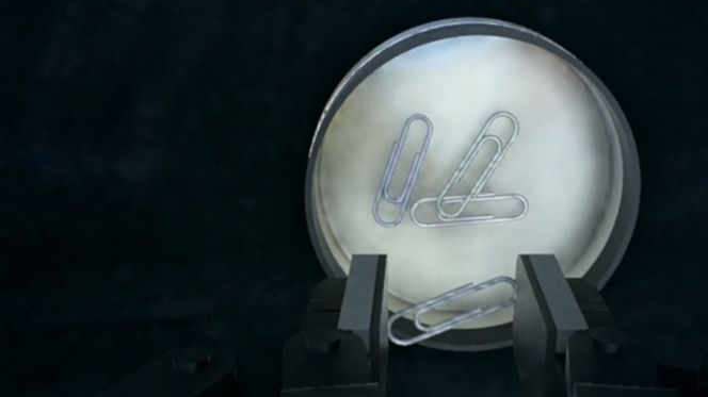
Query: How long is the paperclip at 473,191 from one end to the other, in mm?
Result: 28 mm end to end.
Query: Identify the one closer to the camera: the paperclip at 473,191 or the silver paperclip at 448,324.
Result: Pretty sure it's the silver paperclip.
